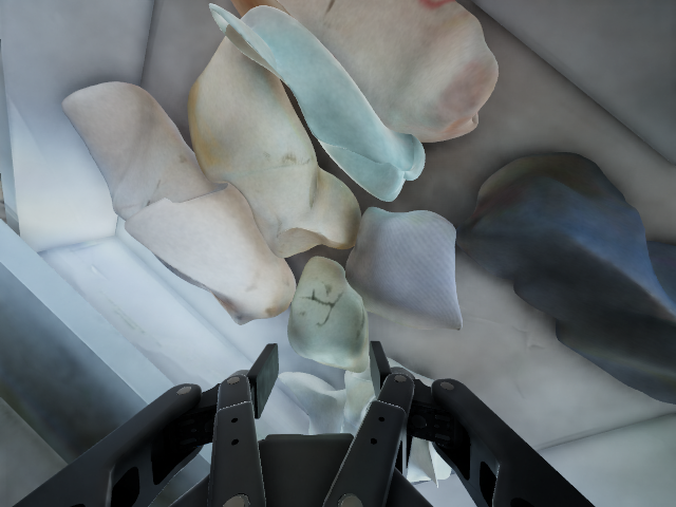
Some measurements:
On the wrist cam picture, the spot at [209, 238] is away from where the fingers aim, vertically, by 0.076 m up.
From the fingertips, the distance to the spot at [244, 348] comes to 0.144 m.
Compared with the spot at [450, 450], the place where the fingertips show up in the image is higher.
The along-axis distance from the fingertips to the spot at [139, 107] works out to 0.021 m.
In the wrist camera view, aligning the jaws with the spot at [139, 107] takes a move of 0.129 m to the left and 0.167 m up.
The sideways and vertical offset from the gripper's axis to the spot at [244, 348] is 0.095 m to the left and 0.046 m down.
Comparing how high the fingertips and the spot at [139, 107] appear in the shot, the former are lower.
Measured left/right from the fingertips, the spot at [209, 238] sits 0.077 m to the left.
